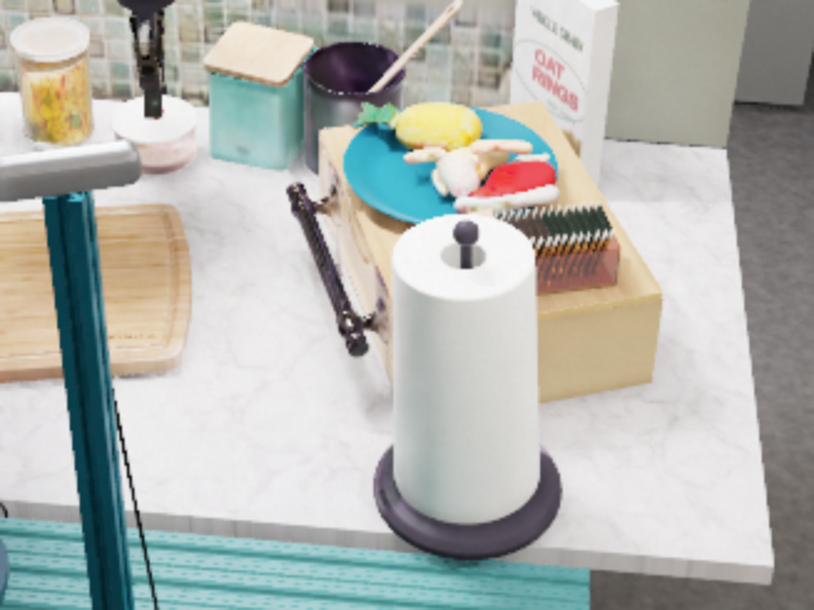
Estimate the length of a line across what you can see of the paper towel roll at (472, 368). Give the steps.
Actual span: about 14.1 cm
Opposite edges: (393, 370), (537, 368)
Apparent span = sqrt((537 - 393)^2 + (370 - 368)^2) = 144 px
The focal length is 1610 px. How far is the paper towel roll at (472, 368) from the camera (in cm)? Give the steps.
Distance from the camera = focal length * actual span / apparent span = 1610 * 14.1 / 144 = 157.6 cm
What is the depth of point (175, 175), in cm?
213.9
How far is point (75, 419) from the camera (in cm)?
107.2
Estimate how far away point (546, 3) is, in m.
2.069
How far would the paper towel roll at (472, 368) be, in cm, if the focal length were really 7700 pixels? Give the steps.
Distance from the camera = focal length * actual span / apparent span = 7700 * 14.1 / 144 = 754.0 cm
